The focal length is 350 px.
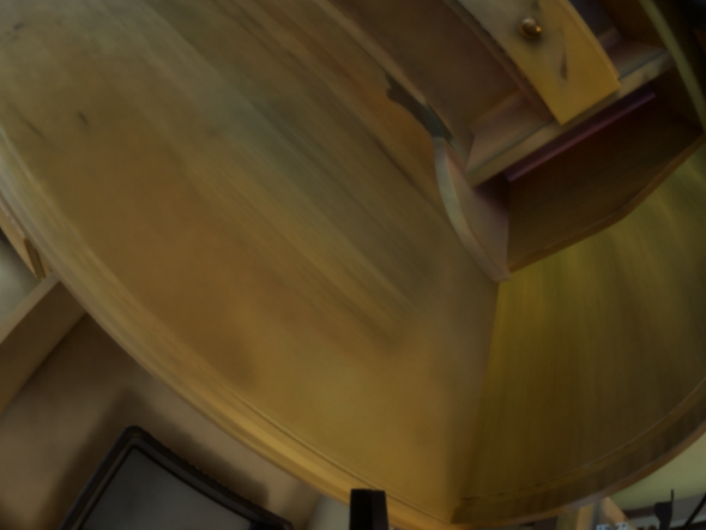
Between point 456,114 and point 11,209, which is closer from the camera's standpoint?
point 11,209

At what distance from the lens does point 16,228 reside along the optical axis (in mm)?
152

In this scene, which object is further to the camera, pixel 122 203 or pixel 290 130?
pixel 290 130

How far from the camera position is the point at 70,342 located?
0.23 m

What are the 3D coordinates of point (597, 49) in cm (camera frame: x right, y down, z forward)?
(23.7, -21.2, 23.4)

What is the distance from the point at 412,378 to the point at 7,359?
294mm

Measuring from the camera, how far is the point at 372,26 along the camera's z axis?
17.93 inches

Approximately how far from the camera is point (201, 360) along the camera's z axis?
0.16 meters

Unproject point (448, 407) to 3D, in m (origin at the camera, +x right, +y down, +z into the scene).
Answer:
(0.078, 0.117, 0.262)

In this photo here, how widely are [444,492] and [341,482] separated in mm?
98

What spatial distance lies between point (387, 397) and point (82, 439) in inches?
10.45

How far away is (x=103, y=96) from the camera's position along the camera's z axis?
0.560 feet

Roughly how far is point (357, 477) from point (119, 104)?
0.29 metres

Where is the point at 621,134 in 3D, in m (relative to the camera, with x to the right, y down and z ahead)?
(0.375, -0.184, 0.361)

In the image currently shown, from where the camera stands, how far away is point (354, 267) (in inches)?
10.07

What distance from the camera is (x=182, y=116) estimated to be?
0.681 ft

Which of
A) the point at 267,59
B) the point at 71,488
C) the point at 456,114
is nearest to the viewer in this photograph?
the point at 71,488

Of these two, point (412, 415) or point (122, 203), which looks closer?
point (122, 203)

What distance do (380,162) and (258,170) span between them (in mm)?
144

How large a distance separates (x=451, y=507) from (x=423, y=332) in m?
0.15

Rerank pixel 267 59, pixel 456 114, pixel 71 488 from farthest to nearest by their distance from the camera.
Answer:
1. pixel 456 114
2. pixel 267 59
3. pixel 71 488

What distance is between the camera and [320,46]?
366 mm

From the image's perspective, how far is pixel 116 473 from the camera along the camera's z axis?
214mm
